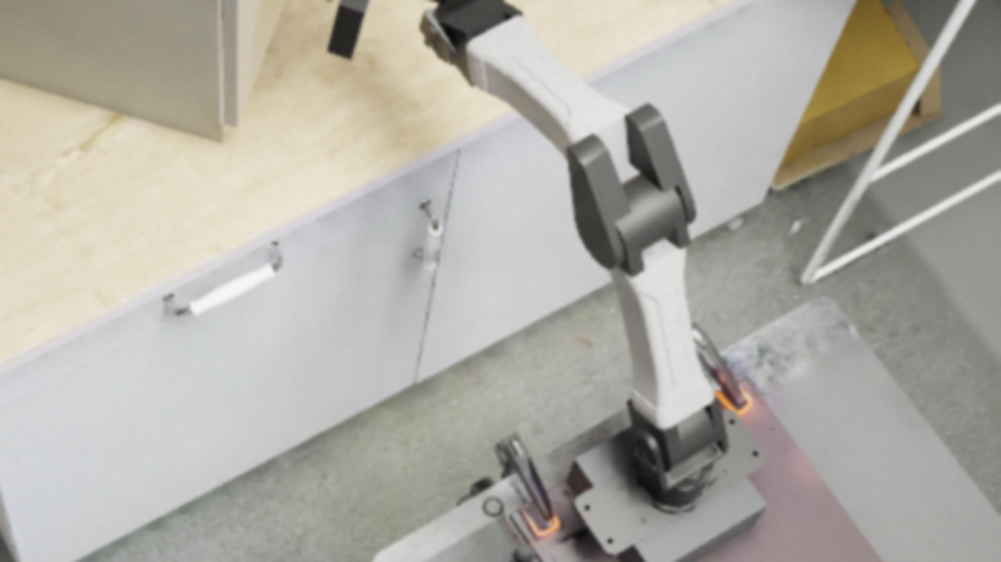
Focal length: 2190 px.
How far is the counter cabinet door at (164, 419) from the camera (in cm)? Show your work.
True size ≈ 60.1 cm
Opposite edges: (0, 498), (430, 292)
Size in the image = √((430 - 0)² + (498 - 292)²) = 477 px
Depth = focal length · true size / size in the image = 2190 · 60.1 / 477 = 275.9 cm
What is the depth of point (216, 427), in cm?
280.4
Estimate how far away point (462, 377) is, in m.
3.210
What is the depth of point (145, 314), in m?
2.380
